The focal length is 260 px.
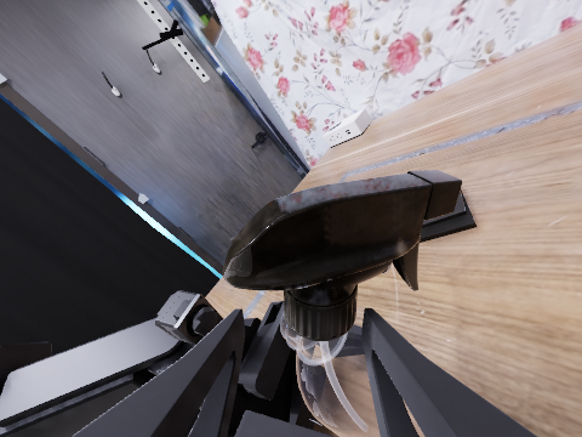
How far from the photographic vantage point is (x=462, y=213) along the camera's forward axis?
0.872 feet

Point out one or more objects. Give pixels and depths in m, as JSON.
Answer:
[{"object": "white box", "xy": [338, 135], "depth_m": 0.772}, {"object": "black spray cap", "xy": [334, 231], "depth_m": 0.086}]

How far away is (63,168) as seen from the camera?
1.390 metres

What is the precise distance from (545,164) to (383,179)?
0.282m

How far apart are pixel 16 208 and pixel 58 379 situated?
152.2 centimetres

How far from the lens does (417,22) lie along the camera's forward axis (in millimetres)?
532

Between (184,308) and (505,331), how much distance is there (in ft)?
0.745

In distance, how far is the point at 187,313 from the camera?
0.169 metres

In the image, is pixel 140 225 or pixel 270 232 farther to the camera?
pixel 140 225

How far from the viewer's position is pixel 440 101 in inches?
21.05

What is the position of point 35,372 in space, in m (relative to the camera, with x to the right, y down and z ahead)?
(-0.226, 0.136, 0.243)

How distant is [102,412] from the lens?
255 millimetres

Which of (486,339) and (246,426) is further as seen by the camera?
(486,339)

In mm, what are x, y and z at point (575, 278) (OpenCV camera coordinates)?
(204, 43, 170)

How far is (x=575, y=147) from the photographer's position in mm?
242

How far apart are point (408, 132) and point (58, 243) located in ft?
5.442

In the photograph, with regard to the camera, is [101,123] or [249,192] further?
[249,192]

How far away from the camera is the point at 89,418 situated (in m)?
0.253
